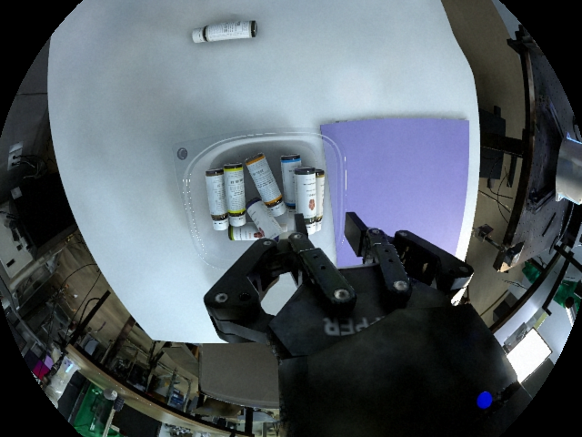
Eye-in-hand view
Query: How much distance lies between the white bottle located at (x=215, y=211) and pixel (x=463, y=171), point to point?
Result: roughly 39.0 centimeters
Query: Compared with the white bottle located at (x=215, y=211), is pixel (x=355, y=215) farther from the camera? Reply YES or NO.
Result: NO
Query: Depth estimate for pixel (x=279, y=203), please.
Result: The depth is 25.2 centimeters.
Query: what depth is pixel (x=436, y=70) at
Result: Depth: 19.9 centimeters.
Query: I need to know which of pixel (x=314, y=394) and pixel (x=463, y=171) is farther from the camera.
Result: pixel (x=463, y=171)
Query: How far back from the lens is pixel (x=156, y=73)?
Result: The depth is 19.2 centimeters.
